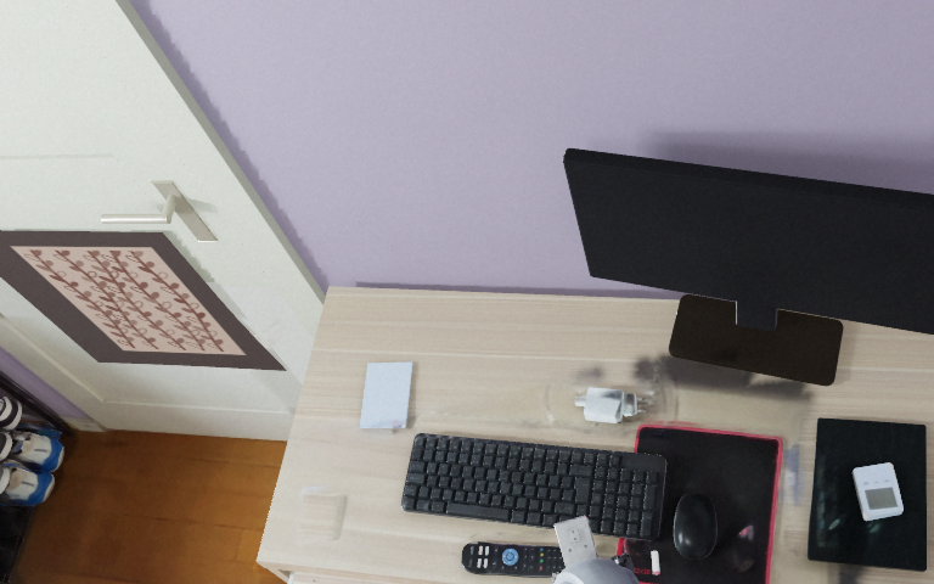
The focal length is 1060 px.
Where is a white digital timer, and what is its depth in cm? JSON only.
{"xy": [879, 501], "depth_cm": 144.4}
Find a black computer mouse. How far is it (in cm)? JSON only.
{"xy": [693, 516], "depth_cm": 148.1}
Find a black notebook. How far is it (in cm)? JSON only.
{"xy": [887, 441], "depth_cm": 149.5}
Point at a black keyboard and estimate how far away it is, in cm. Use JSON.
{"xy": [515, 471], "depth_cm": 158.6}
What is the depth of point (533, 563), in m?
1.51
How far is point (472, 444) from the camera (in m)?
1.62
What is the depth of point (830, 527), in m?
1.45
